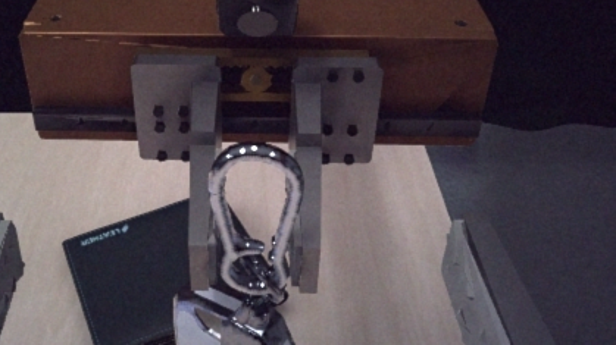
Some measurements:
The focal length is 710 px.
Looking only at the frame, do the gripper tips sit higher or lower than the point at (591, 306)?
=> Higher.
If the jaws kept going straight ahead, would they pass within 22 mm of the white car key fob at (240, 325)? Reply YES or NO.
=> NO.
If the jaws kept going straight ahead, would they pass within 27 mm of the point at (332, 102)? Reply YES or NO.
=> NO.
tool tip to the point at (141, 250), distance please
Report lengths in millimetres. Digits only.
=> 307
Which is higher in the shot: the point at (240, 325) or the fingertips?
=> The fingertips.
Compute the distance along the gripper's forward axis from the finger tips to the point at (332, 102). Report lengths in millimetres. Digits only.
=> 85
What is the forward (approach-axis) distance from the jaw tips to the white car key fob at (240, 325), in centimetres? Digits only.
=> 2.3
